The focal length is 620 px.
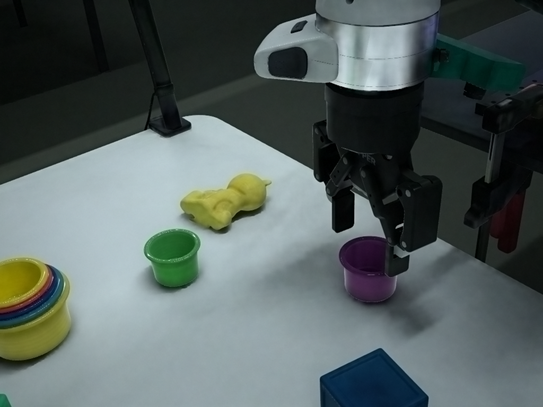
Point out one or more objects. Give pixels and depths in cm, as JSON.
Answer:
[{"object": "dark blue cup", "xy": [53, 283], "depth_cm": 54.0}, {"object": "red cup", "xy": [19, 304], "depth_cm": 51.3}, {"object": "teal cup", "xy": [36, 312], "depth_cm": 51.7}, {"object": "purple cup", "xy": [361, 286], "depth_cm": 56.4}, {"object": "green cup", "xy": [183, 267], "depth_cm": 59.8}, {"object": "yellow toy", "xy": [239, 194], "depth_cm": 69.3}]

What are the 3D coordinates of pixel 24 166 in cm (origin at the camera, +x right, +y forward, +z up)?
(-84.3, 211.4, 12.6)

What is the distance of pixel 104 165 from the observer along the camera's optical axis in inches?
32.50

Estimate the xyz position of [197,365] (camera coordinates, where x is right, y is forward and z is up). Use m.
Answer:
(-0.063, 0.526, -0.137)

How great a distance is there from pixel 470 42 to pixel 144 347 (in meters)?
0.58

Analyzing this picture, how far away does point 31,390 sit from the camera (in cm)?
51.4

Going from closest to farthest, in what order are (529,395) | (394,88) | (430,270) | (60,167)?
(394,88) < (529,395) < (430,270) < (60,167)

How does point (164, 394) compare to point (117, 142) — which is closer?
point (164, 394)

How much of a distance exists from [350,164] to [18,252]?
15.21 inches

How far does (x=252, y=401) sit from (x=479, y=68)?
1.014 ft

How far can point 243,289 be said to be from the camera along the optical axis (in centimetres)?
60.2

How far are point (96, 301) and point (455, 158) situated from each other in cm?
159.3

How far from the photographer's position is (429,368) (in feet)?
1.67

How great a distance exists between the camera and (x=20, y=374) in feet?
1.74

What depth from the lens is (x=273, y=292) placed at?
59.6 cm

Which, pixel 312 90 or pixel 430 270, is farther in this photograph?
pixel 312 90

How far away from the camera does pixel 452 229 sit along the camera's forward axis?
5.494 ft

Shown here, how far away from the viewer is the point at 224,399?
0.49 m
